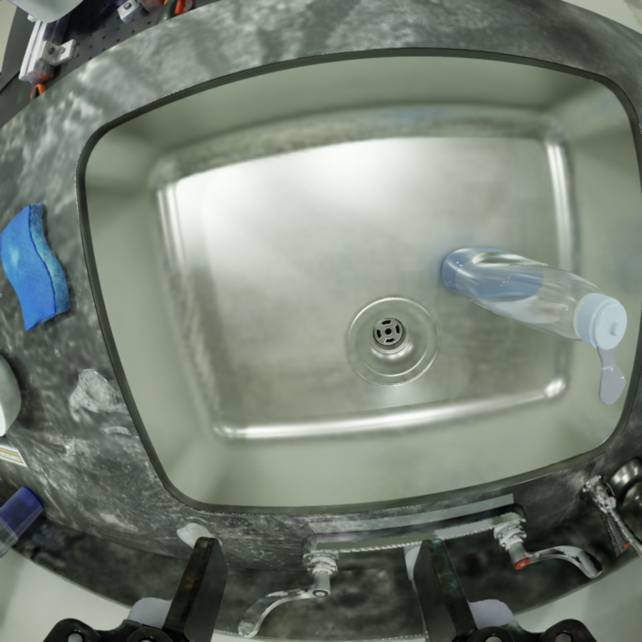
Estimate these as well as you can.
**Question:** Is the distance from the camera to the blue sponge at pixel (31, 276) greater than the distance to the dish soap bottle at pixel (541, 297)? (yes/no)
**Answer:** yes

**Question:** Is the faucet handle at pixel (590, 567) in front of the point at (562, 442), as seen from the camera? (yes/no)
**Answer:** yes

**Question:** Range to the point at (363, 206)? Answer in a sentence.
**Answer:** The z-distance from the camera to the point at (363, 206) is 342 millimeters.

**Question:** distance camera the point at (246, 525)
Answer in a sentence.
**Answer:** Looking through the camera, the point at (246, 525) is about 297 millimeters away.

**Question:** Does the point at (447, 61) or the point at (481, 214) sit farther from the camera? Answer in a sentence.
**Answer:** Between the point at (447, 61) and the point at (481, 214), the more distant from the lens is the point at (481, 214).

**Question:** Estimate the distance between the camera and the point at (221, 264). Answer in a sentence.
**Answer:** Relative to the camera, the point at (221, 264) sits at a depth of 369 millimeters.

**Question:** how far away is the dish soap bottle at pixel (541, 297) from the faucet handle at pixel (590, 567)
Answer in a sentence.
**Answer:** The faucet handle at pixel (590, 567) and the dish soap bottle at pixel (541, 297) are 308 millimeters apart.

